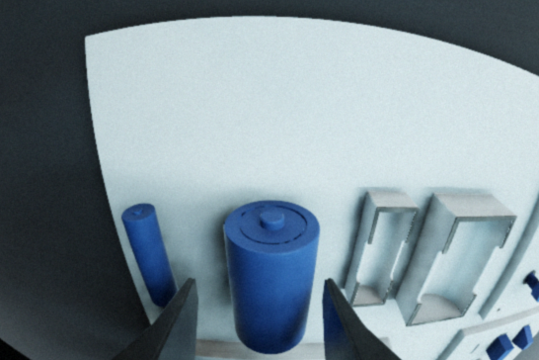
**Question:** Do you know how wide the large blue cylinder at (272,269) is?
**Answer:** 3.0 centimetres wide.

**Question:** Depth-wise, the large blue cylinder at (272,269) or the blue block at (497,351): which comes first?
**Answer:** Closer: the large blue cylinder

